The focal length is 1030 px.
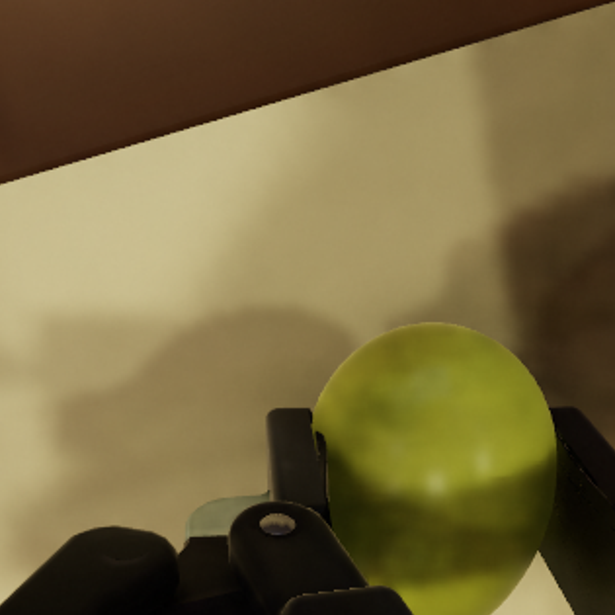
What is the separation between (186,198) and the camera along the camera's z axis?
178mm

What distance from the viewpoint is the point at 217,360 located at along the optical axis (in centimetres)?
19.1

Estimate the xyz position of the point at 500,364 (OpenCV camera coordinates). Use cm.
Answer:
(2.7, 0.9, 15.1)

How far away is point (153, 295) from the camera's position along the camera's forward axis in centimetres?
18.4

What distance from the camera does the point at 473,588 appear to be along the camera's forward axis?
150 millimetres

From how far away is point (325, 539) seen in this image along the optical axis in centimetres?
11.7

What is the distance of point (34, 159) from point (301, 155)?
0.388 feet

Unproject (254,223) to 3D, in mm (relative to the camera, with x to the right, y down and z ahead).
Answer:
(-9, -14, 181)

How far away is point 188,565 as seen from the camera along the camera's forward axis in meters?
0.122

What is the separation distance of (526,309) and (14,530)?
109 millimetres

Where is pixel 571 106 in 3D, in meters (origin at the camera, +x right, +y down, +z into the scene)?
(0.042, -0.032, 0.178)

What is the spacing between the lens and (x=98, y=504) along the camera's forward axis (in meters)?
0.202

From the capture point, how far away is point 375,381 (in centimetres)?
14.9

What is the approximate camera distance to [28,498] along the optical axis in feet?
0.657
